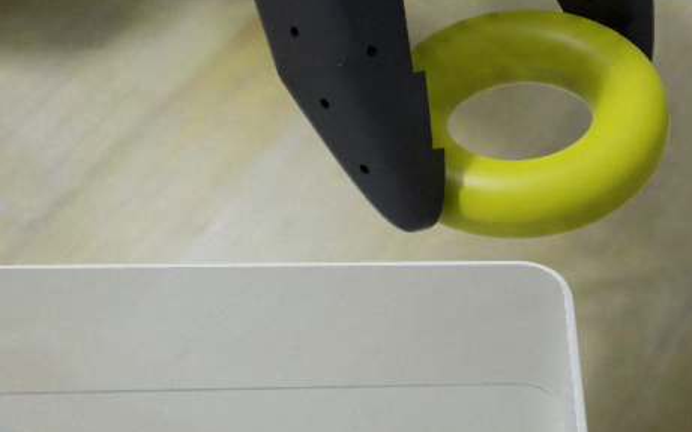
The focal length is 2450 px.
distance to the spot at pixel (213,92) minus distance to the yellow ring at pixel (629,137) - 150 mm
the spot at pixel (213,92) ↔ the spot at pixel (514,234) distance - 161 mm
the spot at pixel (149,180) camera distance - 447 mm
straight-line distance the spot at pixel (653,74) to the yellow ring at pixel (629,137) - 14 mm
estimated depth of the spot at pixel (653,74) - 326 mm
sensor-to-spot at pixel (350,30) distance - 301 mm
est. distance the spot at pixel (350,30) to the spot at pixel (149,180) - 151 mm
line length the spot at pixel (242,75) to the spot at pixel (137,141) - 27 mm
